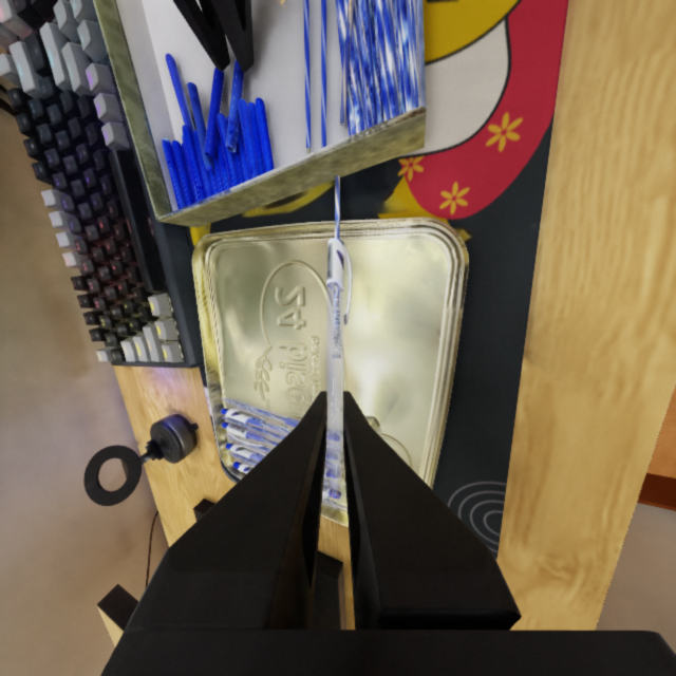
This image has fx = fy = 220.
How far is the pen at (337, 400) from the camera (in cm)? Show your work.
Actual span ~ 13.0 cm
Endpoints: (336, 498), (340, 239)
Span in the image = sqrt((340 - 336)**2 + (498 - 239)**2) = 259 px
Depth = focal length * actual span / span in the image = 220 * 13.0 / 259 = 11.0 cm
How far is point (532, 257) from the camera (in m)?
0.12
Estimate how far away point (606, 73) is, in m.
0.10
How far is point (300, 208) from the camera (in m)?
0.16
